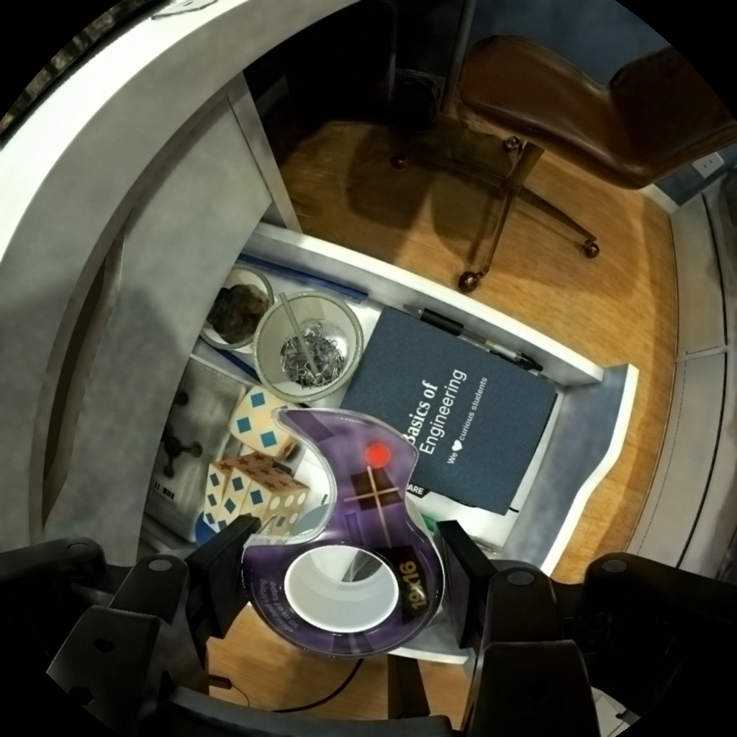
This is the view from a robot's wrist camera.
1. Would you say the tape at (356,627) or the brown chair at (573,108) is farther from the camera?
The brown chair
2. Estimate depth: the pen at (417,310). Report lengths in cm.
Approx. 25.2 centimeters
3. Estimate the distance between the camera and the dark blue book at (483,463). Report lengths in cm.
Approx. 24.1 centimeters
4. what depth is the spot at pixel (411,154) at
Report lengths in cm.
Approx. 78.4 centimeters
